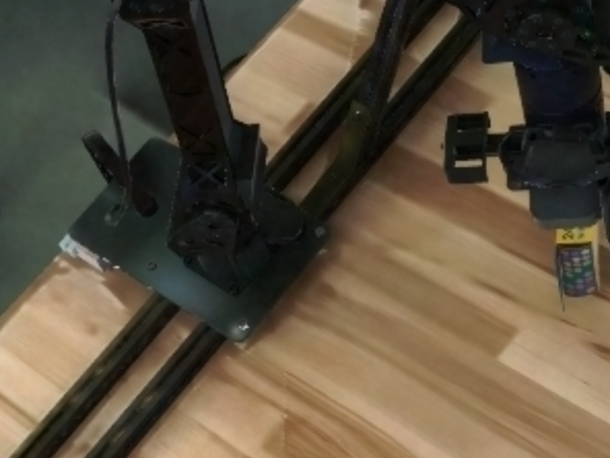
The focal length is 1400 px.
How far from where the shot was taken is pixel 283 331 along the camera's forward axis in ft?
3.87

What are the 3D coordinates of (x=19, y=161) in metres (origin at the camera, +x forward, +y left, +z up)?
(2.469, 0.507, 0.119)

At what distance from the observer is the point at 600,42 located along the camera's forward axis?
882 millimetres

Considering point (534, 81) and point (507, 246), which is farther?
point (507, 246)

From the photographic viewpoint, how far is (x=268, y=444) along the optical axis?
3.684 feet

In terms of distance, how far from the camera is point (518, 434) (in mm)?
1079

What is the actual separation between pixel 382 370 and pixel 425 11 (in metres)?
0.37

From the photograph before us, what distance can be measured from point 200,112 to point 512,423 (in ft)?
1.11

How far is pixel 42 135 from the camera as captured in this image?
2492 millimetres

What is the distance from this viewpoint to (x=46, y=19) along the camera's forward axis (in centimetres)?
265.7

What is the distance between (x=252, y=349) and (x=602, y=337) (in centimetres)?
28.6

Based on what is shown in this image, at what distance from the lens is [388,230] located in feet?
3.97

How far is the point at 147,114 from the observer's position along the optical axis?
2.46 metres

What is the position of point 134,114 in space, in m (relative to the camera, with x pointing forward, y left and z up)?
(2.467, 0.301, 0.203)

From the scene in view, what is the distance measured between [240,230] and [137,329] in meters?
0.15

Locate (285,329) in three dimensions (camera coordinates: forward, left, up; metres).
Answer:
(1.179, 0.017, -0.084)

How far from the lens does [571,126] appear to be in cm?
96.8

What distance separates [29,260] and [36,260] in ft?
0.04

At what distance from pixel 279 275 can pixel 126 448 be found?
191 millimetres
